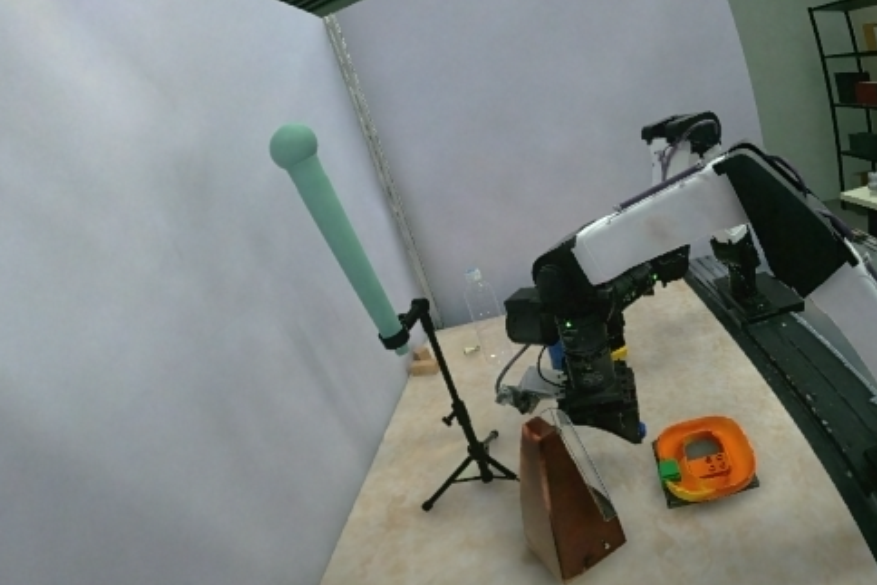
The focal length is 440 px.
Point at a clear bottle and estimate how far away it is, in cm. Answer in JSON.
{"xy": [488, 328], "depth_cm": 91.9}
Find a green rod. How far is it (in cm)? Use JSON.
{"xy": [316, 183], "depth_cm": 39.0}
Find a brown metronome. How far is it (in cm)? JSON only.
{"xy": [569, 508], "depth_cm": 42.0}
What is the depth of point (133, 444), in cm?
34.5
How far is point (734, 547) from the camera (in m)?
0.389
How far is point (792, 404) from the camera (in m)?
0.540
